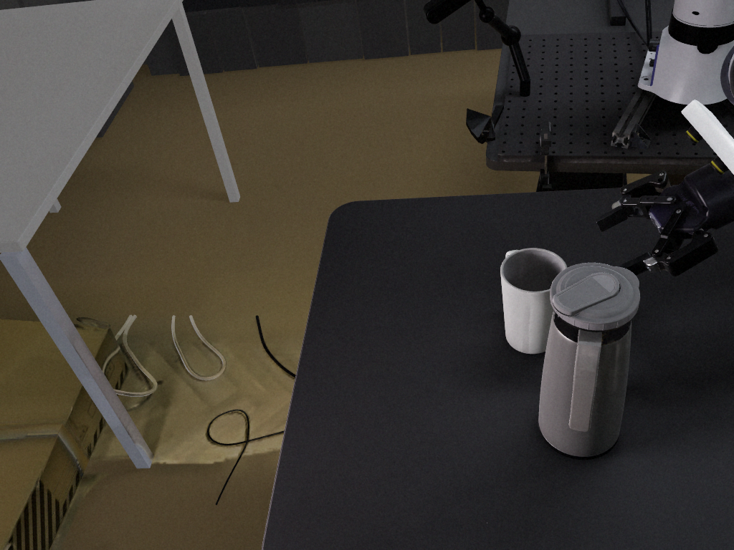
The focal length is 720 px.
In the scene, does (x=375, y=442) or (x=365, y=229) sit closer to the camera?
(x=375, y=442)

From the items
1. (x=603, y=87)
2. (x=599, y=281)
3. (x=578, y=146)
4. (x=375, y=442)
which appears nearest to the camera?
(x=599, y=281)

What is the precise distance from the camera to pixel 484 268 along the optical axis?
3.657 feet

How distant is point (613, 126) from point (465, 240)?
1.366 feet

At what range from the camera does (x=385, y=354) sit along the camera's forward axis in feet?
3.326

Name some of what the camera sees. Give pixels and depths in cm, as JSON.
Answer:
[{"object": "silver flask", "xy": [587, 362], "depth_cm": 70.7}, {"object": "grey flask lid", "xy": [608, 306], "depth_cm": 71.0}]

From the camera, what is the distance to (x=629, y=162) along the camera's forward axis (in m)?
1.281

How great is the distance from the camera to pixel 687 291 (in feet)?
3.372

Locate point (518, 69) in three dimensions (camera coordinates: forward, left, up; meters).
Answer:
(1.436, -0.301, 0.410)

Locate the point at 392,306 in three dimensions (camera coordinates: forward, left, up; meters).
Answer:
(1.081, -0.038, -0.047)

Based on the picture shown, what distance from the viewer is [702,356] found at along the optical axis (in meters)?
0.942

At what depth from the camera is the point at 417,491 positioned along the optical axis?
2.795ft

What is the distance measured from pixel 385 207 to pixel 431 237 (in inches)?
4.65

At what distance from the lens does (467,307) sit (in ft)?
3.475

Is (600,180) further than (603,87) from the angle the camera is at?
Yes

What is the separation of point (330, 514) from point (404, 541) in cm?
9.4

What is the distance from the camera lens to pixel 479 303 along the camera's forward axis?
106.2cm

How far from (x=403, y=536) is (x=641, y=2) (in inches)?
58.14
